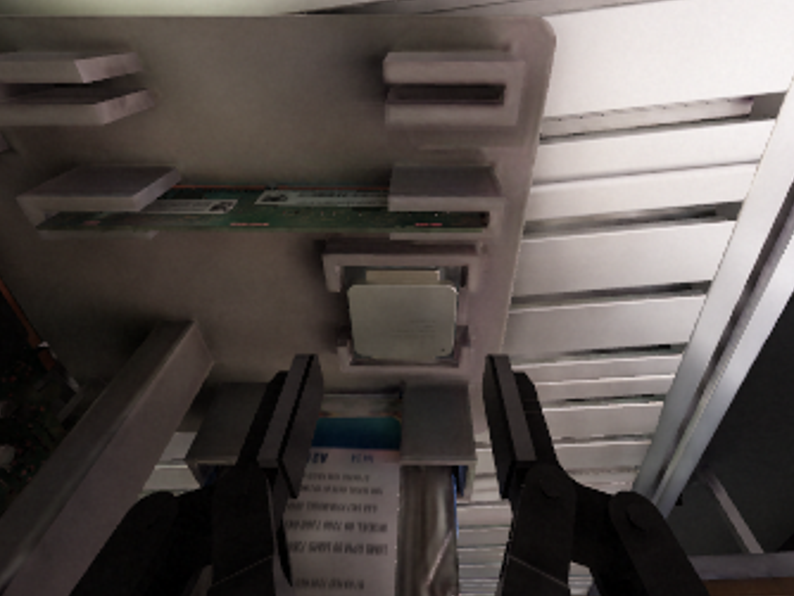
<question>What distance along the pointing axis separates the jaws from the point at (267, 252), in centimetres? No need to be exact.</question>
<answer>I'd say 4 cm.</answer>
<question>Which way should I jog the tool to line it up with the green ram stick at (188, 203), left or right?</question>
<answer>My answer: left.</answer>
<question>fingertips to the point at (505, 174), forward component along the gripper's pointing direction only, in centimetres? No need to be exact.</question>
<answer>Still 4 cm.</answer>
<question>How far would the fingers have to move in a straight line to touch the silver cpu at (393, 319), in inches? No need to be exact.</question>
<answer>My estimate: 1 in.</answer>
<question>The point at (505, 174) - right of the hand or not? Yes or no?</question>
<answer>Yes.</answer>
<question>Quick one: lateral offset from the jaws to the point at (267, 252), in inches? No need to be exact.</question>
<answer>My estimate is 2 in left.</answer>
